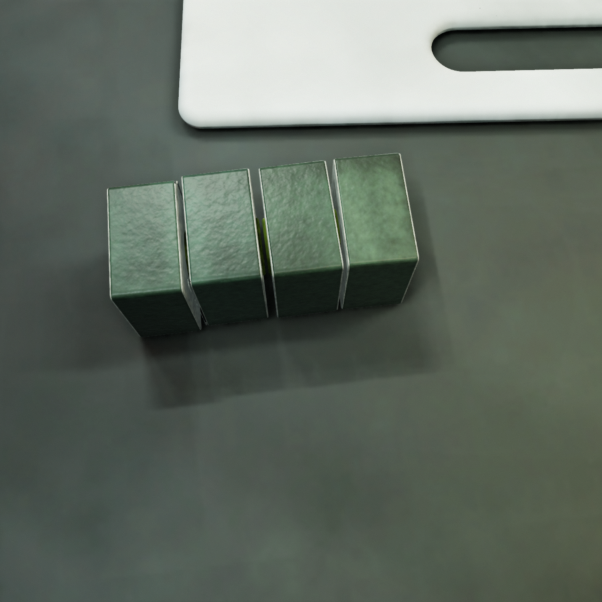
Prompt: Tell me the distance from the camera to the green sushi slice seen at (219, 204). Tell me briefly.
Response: 19.8cm, roughly.

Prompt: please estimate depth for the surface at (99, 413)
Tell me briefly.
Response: 21.5cm from the camera.

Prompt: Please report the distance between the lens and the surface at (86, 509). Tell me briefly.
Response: 20.5cm.

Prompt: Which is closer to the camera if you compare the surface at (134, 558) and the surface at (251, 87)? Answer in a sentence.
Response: The surface at (134, 558) is the nearer one.

